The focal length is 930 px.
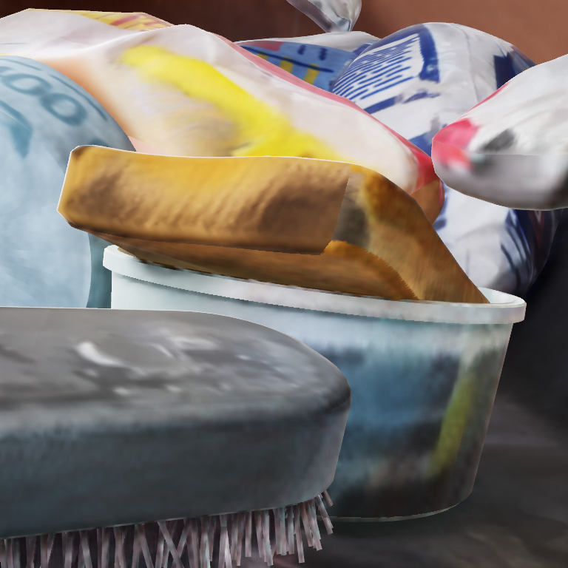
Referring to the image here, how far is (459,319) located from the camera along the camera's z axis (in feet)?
0.780

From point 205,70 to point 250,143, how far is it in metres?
0.028

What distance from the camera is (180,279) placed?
237 mm

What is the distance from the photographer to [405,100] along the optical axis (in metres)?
0.502

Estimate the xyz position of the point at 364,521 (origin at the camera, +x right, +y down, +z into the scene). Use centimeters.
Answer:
(2.1, 6.2, 24.4)

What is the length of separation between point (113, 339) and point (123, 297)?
84 millimetres

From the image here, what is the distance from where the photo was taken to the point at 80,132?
0.300 meters

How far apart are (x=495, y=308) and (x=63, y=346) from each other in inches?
4.84

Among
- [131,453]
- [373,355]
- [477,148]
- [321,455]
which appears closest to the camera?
[131,453]

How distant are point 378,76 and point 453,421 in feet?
1.034

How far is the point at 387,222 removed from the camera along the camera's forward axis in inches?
8.19

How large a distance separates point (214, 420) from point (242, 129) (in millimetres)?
161

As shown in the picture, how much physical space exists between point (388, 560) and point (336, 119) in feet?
0.448

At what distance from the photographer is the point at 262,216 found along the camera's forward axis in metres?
0.206

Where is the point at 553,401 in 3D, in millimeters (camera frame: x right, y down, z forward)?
(115, 50, 397)

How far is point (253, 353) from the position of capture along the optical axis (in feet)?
0.612

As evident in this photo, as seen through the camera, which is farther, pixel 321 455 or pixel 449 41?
pixel 449 41

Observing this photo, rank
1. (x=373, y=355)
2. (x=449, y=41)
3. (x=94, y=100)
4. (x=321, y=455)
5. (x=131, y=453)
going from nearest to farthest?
(x=131, y=453) → (x=321, y=455) → (x=373, y=355) → (x=94, y=100) → (x=449, y=41)

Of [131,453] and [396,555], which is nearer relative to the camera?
[131,453]

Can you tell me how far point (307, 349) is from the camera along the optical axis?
0.644 ft

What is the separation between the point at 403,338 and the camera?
9.22 inches

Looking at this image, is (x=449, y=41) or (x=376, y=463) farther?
(x=449, y=41)

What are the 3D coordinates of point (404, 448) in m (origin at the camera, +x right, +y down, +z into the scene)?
(0.031, 0.043, 0.242)
